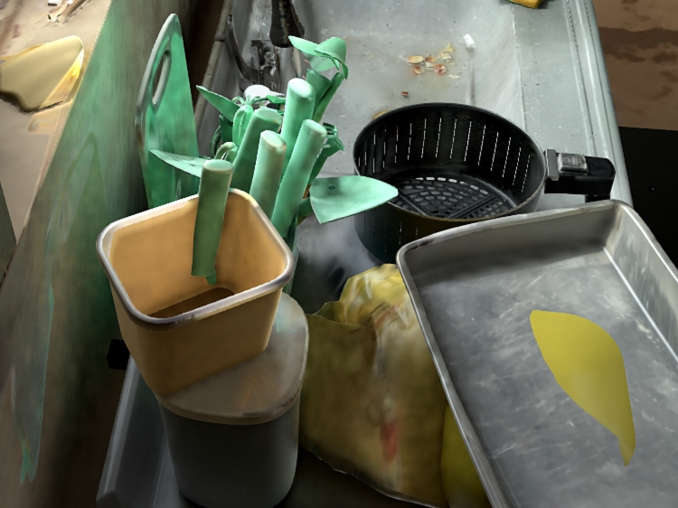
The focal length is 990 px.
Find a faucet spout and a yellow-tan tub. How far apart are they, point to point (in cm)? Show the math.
Faucet spout: at (282, 11), depth ≈ 118.8 cm
Yellow-tan tub: at (142, 255), depth ≈ 82.6 cm
Offset in the image plane ≈ 29.4 cm
Depth offset = 118.8 - 82.6 = 36.2 cm
Total distance = √(offset in the image plane² + depth offset²) = √(29.4² + 36.2²) = 46.6 cm
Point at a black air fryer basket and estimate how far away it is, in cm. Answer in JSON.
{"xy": [552, 173], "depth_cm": 108.7}
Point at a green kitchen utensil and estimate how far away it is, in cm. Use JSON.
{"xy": [280, 221], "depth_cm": 90.9}
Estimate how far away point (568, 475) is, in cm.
84.7
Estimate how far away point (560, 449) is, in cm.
86.4
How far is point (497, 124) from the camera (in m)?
1.192
